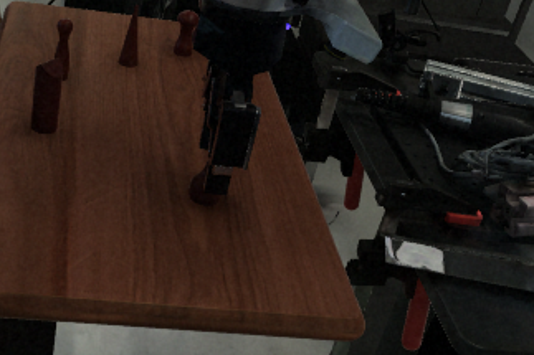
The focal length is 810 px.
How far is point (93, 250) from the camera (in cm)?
67.0
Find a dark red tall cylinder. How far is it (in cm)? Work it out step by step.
Position in the image: (45, 80)
Endpoints: (43, 133), (50, 59)
Size in the image = sqrt((50 - 43)^2 + (133 - 59)^2) = 74 px
True size: about 7.6 cm
Depth = focal length * true size / size in the image = 810 * 7.6 / 74 = 83.2 cm
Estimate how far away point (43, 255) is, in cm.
65.4
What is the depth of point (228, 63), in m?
0.656
